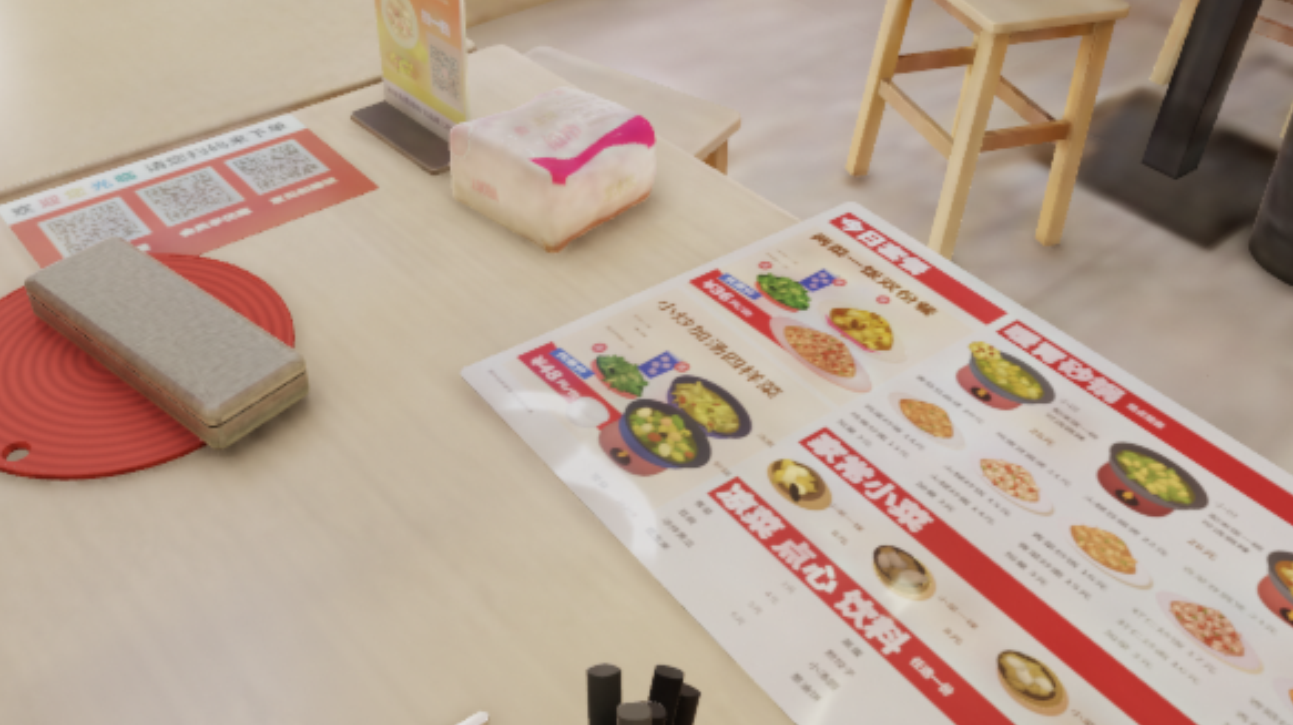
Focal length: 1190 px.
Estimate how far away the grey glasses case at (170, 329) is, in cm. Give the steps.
True size ≈ 6.2 cm
Endpoints: (130, 385), (201, 289)
Apparent size = √((201 - 130)² + (385 - 289)²) = 119 px
Depth = focal length · true size / apparent size = 1190 · 6.2 / 119 = 62.0 cm
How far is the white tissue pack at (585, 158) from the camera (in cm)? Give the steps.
True size ≈ 12.6 cm
Endpoints: (465, 203), (653, 133)
Apparent size = √((653 - 465)² + (203 - 133)²) = 201 px
Depth = focal length · true size / apparent size = 1190 · 12.6 / 201 = 74.6 cm
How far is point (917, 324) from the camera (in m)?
0.68
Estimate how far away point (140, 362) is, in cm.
58.3
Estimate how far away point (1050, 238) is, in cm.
206.0
